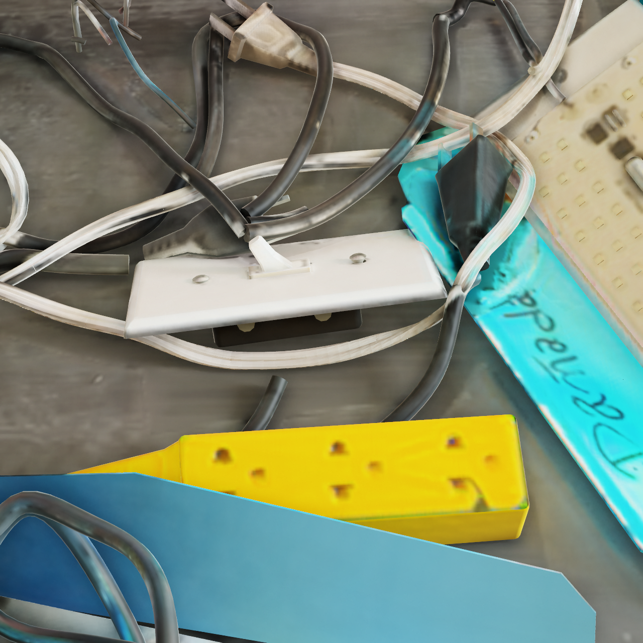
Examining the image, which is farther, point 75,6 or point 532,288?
point 75,6

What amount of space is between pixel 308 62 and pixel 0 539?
10.49 inches

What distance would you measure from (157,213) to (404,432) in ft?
0.49

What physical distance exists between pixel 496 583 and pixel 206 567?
94 millimetres

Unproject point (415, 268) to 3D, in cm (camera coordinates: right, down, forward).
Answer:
(3.5, -2.0, 55.6)

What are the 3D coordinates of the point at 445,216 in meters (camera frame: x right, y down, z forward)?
(0.048, -0.041, 0.583)

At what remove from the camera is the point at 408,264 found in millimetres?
560

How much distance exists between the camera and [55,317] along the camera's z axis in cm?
57.4

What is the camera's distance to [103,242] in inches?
23.96

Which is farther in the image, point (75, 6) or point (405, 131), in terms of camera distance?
point (75, 6)

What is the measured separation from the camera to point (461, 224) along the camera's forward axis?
1.878ft

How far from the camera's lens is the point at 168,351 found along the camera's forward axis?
0.57 m

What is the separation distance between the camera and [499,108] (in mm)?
608

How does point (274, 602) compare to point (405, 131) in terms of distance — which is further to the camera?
point (405, 131)

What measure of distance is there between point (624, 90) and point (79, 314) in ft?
0.77

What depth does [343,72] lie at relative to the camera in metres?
0.65

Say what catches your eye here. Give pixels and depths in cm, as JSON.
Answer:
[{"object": "white switch plate", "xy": [264, 310], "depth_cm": 53.8}, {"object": "white cord", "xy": [177, 348], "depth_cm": 57.1}, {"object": "black plug", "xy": [479, 195], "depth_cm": 57.4}]

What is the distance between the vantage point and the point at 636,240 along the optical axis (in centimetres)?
58.0
